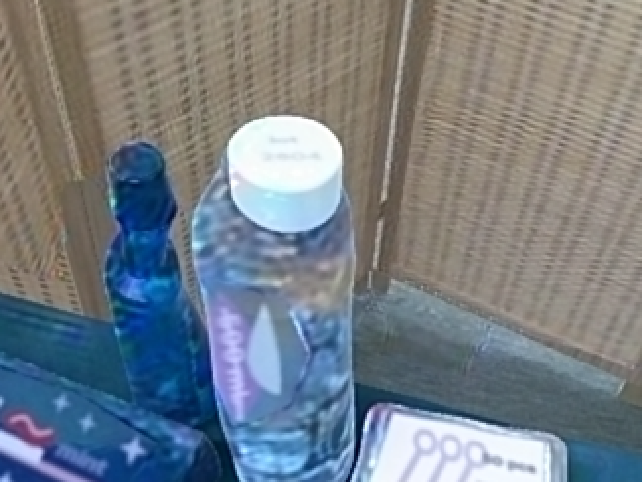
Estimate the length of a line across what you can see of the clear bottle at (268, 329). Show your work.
True span ≈ 4.9 cm
Edge pixels: (209, 329), (351, 329)
Span in the image = 351 - 209 = 142 px
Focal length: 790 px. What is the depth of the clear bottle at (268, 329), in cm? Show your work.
Distance = focal length × true span / span in the image = 790 × 4.9 / 142 = 27.3 cm
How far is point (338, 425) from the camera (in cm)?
31.5
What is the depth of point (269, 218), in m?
0.223
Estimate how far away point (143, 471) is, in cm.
30.8
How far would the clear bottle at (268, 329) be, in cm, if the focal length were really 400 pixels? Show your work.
Distance = focal length × true span / span in the image = 400 × 4.9 / 142 = 13.8 cm
